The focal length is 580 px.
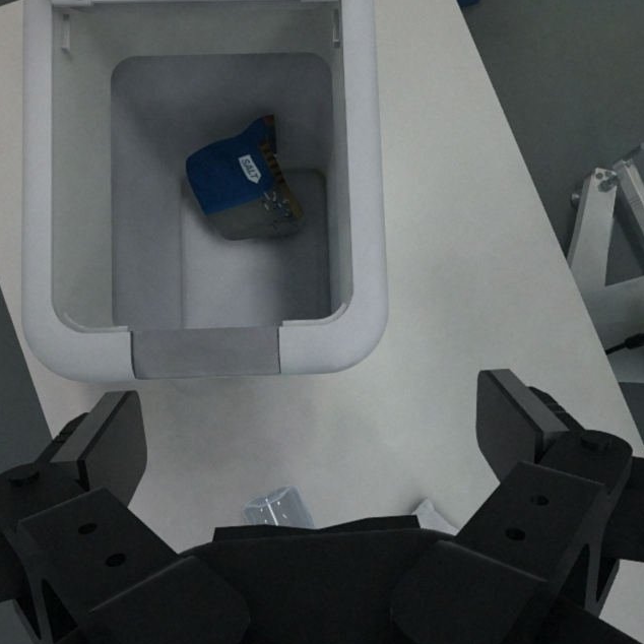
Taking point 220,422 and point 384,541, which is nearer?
point 384,541

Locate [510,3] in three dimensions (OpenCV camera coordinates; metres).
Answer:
(0.476, -0.804, 1.469)

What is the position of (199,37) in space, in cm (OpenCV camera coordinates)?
(-8.0, -18.7, 38.2)

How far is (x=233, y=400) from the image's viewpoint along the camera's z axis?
24.56 inches

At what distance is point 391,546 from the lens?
0.081 m

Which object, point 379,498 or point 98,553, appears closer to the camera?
point 98,553

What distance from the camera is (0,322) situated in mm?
1368

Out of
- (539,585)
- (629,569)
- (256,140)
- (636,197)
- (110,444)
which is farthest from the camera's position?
(636,197)

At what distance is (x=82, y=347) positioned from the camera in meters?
0.293

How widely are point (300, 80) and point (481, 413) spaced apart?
1.310ft

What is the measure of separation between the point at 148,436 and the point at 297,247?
0.258 metres

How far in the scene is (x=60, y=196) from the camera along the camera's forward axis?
311 millimetres

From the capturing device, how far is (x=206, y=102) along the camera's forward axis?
0.500 metres

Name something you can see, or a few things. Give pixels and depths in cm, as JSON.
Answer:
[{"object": "packet", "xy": [242, 162], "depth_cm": 52.8}]

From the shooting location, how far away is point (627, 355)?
94.4 cm

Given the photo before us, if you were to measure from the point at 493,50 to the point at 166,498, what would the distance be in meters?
1.347

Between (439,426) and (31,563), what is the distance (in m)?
0.576

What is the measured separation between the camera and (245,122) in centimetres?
53.7
